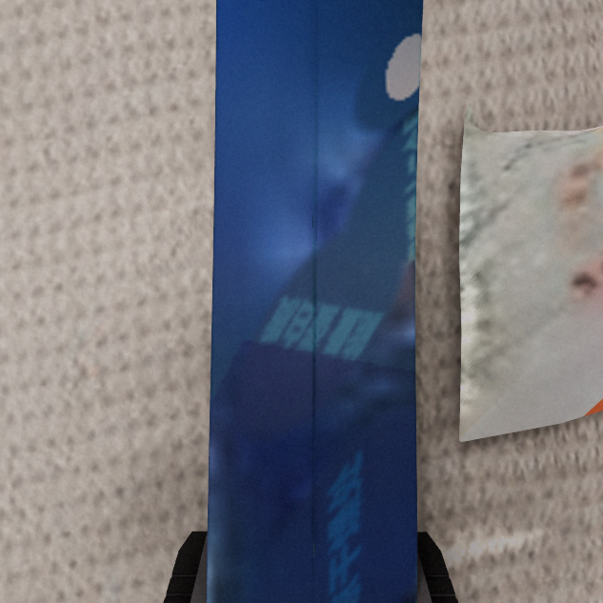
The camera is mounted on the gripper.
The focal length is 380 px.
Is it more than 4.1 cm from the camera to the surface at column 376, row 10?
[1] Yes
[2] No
1
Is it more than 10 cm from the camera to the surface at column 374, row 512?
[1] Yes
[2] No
2
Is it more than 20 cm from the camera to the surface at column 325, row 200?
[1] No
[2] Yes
1
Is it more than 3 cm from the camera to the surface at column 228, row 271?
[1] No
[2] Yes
2
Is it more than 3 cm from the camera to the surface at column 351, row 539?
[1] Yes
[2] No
1
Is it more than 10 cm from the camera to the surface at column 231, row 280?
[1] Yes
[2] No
2
